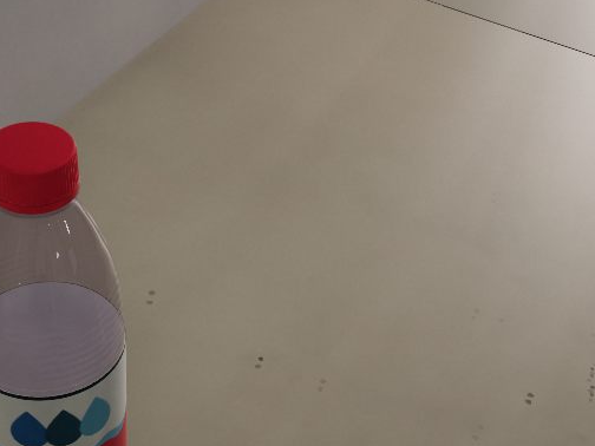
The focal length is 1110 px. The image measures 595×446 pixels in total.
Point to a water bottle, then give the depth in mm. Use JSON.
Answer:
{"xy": [28, 280], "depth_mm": 393}

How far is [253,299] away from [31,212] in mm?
290

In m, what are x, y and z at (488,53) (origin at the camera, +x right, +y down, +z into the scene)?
(0.155, -0.137, 0.895)

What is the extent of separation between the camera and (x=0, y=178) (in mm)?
375

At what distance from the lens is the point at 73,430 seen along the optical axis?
440 millimetres

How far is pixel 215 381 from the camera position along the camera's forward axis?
0.609 meters

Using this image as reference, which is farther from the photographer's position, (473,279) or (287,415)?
(473,279)

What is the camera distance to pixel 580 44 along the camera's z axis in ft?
3.027

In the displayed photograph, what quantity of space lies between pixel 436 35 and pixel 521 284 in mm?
291

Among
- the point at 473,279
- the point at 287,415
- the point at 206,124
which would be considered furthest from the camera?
the point at 206,124

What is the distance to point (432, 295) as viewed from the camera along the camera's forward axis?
0.677 meters

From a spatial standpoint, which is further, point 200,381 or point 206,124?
point 206,124

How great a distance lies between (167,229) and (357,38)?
0.917ft

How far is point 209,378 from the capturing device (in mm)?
610

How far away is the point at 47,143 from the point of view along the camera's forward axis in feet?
1.260

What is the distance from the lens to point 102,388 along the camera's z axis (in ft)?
1.432

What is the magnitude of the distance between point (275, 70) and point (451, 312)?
10.67 inches

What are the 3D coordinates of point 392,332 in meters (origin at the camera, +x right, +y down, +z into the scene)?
(0.056, 0.064, 0.650)
